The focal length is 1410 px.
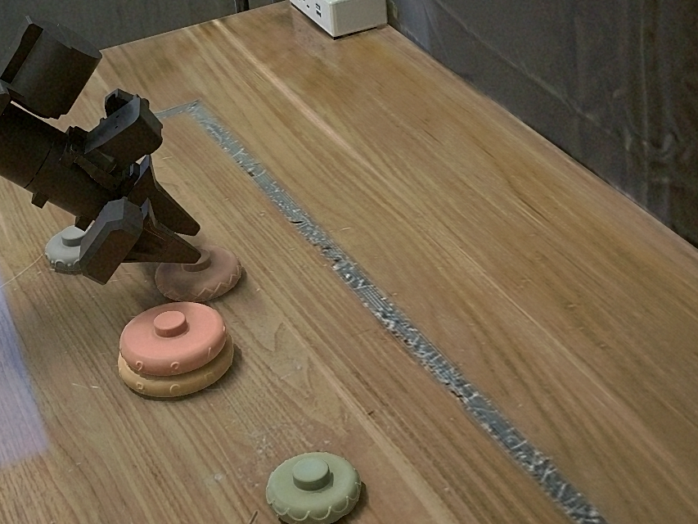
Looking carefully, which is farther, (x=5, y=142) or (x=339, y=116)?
(x=339, y=116)

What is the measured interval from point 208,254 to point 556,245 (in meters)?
0.304

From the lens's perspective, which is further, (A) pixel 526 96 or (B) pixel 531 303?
(A) pixel 526 96

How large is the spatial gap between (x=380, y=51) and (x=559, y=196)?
0.394 meters

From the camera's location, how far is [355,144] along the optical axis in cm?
143.7

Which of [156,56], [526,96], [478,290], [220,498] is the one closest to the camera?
[220,498]

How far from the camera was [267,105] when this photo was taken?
153.5 centimetres

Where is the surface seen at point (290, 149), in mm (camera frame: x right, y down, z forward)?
(-60, -115, 1443)

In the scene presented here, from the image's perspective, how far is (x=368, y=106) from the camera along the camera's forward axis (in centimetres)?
150.6

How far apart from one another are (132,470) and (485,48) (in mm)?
642

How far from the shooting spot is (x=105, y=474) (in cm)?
104.0

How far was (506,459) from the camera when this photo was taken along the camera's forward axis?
1.009 m

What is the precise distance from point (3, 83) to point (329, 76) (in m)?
0.529

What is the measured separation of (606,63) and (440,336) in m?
0.298

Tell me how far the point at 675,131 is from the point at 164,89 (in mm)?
640

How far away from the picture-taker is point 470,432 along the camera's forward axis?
103.8 centimetres

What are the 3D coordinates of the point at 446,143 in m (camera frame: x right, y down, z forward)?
(0.098, -0.118, 1.418)

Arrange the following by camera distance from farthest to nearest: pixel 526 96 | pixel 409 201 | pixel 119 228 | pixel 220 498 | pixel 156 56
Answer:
pixel 156 56 → pixel 526 96 → pixel 409 201 → pixel 119 228 → pixel 220 498

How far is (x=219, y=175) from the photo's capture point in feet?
4.631

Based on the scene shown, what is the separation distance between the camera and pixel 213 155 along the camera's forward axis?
1.450m

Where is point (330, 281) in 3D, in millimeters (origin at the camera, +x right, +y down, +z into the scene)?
(-16, 17, 1228)

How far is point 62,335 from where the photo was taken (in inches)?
47.26
